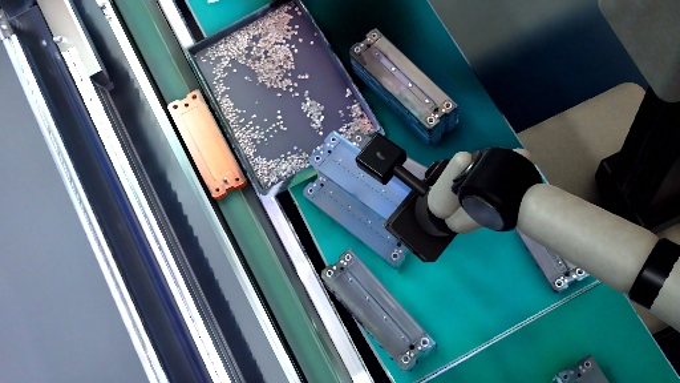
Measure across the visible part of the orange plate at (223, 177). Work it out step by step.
Actual span: about 5.1 cm
Edge pixels: (191, 153), (222, 137)
Span in pixels = sqrt((222 - 191)^2 + (153 - 137)^2) = 35 px
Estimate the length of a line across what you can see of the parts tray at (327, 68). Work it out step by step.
Actual span: about 19.4 cm
Edge pixels: (223, 126), (341, 61)
Span in pixels = sqrt((341 - 223)^2 + (126 - 61)^2) = 135 px
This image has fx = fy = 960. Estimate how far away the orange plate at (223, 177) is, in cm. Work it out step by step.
Distance = focal length * actual span / span in pixels = 960 * 5.1 / 35 = 139.9 cm
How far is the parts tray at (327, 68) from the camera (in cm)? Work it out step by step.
Distance = focal length * actual span / span in pixels = 960 * 19.4 / 135 = 138.0 cm
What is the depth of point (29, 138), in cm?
166.0
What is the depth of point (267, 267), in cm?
132.5
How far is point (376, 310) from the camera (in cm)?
123.1
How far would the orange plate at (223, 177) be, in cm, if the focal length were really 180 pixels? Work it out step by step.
Distance = focal length * actual span / span in pixels = 180 * 5.1 / 35 = 26.2 cm
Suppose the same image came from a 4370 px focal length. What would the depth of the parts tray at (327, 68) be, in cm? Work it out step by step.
Distance = focal length * actual span / span in pixels = 4370 * 19.4 / 135 = 628.0 cm
